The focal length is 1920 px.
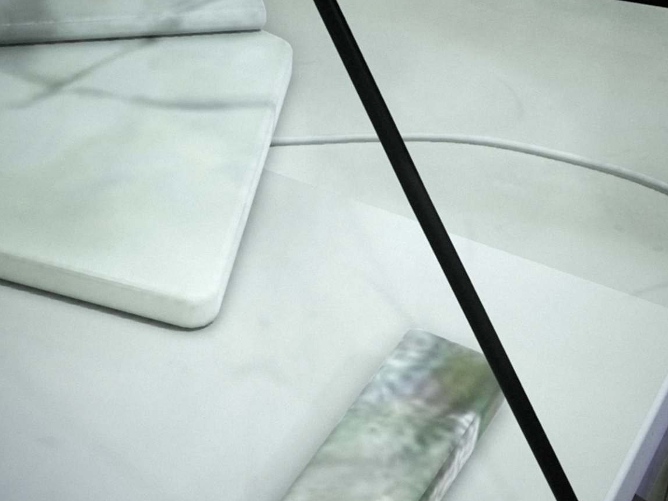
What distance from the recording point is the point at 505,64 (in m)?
0.822

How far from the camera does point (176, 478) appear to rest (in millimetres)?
625

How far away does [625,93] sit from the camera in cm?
81.1

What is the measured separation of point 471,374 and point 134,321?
124 mm

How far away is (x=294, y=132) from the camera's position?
2.542 ft

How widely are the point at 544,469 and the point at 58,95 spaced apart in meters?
0.401

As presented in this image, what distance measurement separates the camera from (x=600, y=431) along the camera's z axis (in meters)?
0.655

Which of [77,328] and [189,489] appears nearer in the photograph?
[189,489]

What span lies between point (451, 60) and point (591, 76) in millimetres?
60

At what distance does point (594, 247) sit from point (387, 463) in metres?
0.162

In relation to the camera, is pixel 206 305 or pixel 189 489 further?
pixel 206 305

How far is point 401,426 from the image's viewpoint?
622mm

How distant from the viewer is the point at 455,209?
2.438 feet

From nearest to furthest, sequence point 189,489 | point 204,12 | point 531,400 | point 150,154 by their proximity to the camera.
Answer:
point 189,489, point 531,400, point 150,154, point 204,12

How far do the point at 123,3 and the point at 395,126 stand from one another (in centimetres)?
42.8

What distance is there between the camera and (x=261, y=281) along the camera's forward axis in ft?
2.307

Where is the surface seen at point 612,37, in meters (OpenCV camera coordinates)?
(0.122, -0.094, 0.844)

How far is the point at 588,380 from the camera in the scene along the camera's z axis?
2.211 feet

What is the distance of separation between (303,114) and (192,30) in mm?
58

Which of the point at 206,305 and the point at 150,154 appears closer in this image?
the point at 206,305

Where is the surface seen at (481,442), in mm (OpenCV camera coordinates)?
(50, 65, 647)

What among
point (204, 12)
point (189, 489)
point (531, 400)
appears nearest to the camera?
point (189, 489)

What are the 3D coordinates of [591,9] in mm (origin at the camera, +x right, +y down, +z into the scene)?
(116, -108, 860)
